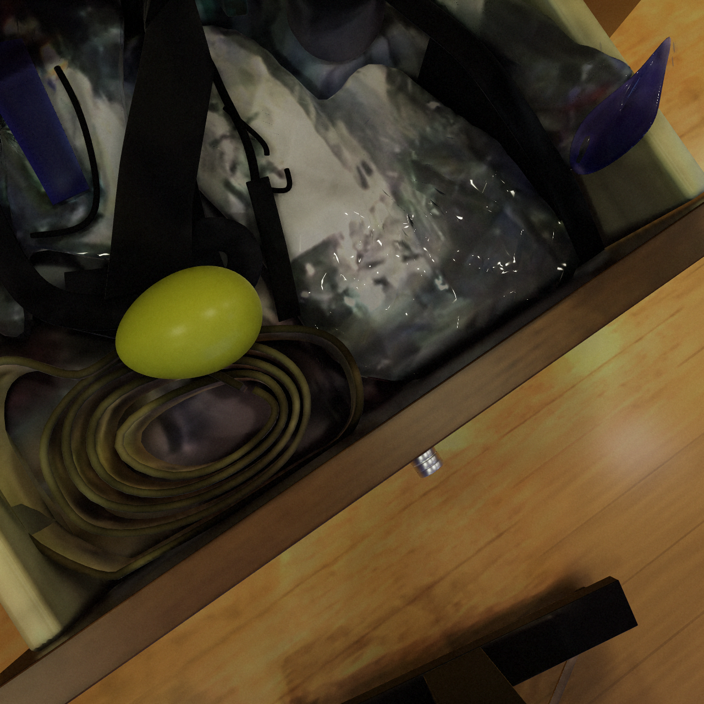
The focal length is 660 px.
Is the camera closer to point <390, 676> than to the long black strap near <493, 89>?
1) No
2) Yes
1
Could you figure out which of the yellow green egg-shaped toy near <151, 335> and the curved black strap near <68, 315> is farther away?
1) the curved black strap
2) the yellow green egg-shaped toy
1
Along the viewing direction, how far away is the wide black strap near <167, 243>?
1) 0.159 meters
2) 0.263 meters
2
